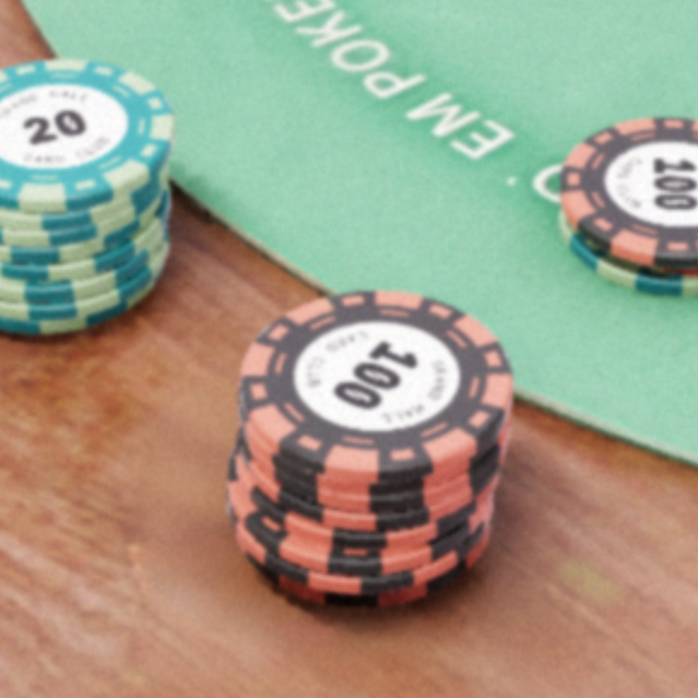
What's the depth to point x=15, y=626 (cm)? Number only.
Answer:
39.9
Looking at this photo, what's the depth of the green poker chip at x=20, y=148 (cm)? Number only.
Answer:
44.0
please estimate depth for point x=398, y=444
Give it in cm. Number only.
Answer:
37.9
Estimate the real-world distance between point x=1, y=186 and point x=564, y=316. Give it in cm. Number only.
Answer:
9.5
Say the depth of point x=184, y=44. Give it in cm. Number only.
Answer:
50.8
